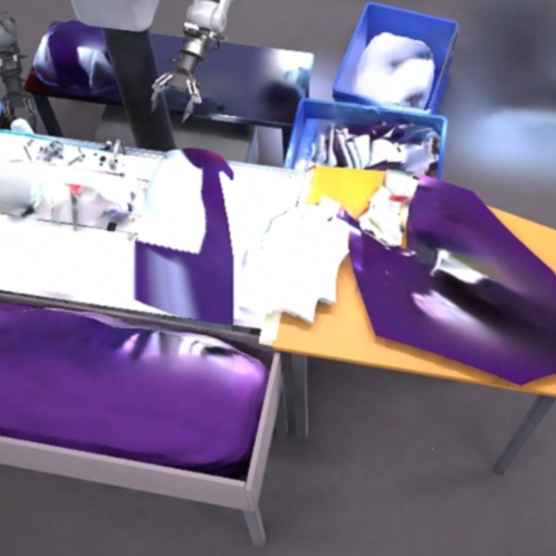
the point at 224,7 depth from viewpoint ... 2.3 m
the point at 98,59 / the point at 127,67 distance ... 0.6 m
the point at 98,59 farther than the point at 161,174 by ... 0.6 m
